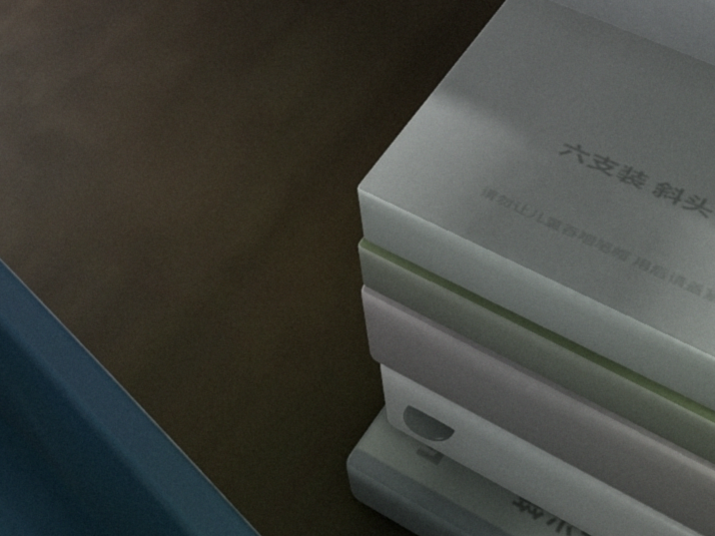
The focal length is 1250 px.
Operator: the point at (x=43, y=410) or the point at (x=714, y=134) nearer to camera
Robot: the point at (x=714, y=134)
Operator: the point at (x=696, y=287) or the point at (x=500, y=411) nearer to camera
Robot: the point at (x=696, y=287)
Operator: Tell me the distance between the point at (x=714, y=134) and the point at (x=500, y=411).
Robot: around 5.7 centimetres
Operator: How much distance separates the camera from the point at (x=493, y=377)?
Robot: around 19.7 centimetres
